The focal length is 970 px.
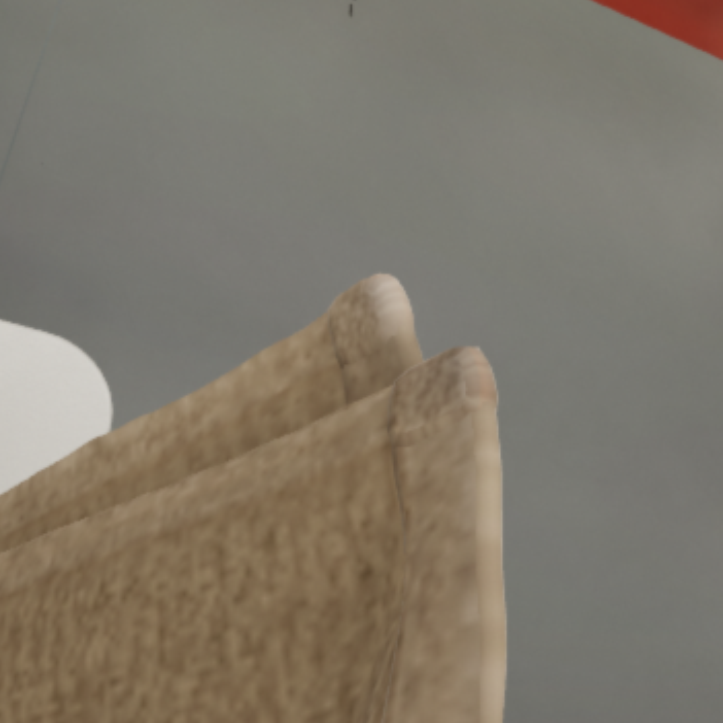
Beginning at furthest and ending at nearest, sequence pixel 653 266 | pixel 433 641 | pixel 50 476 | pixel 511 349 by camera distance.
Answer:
pixel 653 266, pixel 511 349, pixel 50 476, pixel 433 641

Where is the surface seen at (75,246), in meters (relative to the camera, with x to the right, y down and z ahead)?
(-0.396, -0.162, 1.382)

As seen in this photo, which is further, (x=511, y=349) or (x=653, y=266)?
(x=653, y=266)

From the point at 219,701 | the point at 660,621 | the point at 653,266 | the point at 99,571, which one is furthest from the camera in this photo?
the point at 653,266

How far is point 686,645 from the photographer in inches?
59.76

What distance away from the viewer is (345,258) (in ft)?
5.145

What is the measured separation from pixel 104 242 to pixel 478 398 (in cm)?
133.1

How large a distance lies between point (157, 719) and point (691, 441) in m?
1.668

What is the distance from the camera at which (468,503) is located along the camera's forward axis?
0.435ft

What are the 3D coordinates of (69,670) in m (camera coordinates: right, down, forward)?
(-0.053, 0.057, 0.188)

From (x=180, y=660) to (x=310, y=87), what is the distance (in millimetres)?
1620

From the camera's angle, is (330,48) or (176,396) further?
(330,48)

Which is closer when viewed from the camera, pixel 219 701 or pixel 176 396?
pixel 219 701

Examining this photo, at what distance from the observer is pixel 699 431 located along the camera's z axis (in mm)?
1733

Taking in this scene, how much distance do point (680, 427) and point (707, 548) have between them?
0.222m

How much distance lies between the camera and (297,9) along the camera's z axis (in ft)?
5.810

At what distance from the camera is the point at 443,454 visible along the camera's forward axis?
0.140 m

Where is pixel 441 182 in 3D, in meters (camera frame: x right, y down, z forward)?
(0.146, -0.324, 1.734)

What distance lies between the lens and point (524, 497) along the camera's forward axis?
1512 mm

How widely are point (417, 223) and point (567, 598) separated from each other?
66.5 cm

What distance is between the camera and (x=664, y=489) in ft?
5.376

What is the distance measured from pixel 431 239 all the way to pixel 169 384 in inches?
21.54

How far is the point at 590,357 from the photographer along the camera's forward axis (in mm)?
1700
